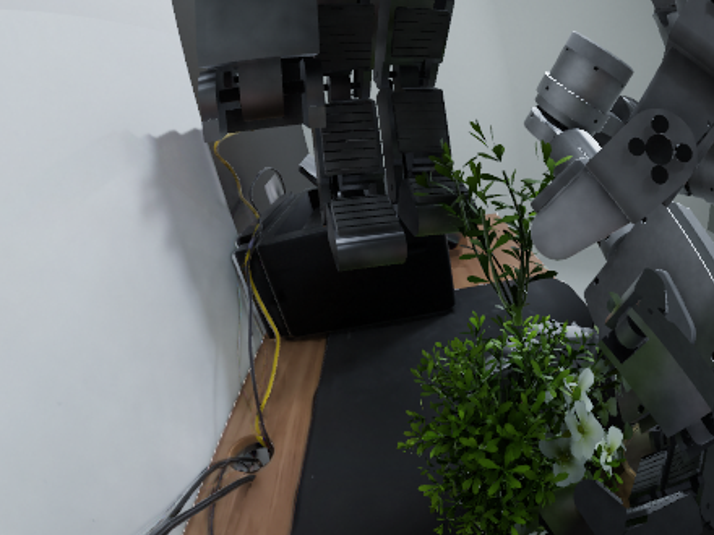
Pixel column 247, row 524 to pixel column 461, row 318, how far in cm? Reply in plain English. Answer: Just about 37.5 cm.
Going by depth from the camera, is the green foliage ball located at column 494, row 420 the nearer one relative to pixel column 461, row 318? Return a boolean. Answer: true
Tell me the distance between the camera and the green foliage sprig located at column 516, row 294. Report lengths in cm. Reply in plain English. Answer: I'd say 12.2 cm.
